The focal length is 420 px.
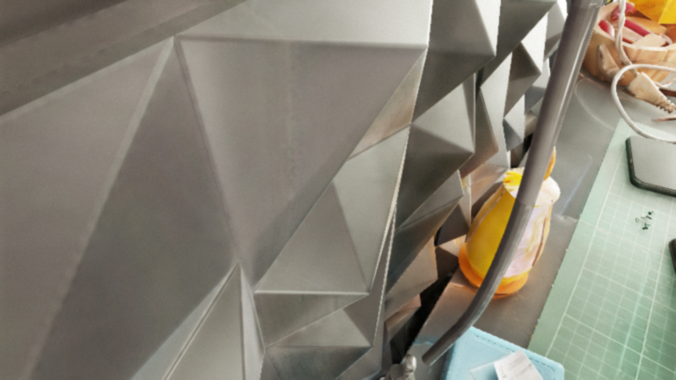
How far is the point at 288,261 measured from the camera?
0.391ft

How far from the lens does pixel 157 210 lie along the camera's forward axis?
0.064 m

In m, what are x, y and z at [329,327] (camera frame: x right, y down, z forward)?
(-0.003, 0.055, 0.167)

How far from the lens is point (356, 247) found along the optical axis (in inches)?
5.20

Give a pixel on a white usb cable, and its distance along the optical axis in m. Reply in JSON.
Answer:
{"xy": [642, 134], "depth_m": 0.432}

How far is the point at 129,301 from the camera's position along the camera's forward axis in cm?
6.1

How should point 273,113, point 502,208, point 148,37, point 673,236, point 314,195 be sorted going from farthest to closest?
point 673,236 → point 502,208 → point 314,195 → point 273,113 → point 148,37

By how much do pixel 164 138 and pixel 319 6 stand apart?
0.038 metres

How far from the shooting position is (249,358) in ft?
0.361

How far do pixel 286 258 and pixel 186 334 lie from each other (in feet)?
0.121

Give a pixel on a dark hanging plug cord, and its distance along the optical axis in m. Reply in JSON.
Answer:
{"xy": [559, 79], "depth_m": 0.075}

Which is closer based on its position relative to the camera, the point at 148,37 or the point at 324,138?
the point at 148,37

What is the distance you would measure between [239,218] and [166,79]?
3.8cm

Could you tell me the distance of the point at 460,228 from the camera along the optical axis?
0.305m

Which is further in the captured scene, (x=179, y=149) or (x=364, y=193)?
(x=364, y=193)

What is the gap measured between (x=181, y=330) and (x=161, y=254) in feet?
0.073

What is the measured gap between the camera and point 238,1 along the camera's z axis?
6.8cm

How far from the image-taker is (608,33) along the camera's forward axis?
522 mm

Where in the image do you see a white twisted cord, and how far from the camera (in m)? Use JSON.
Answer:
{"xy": [621, 22], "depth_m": 0.469}

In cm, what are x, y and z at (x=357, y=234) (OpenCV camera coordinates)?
(0.6, 1.4, 13.3)
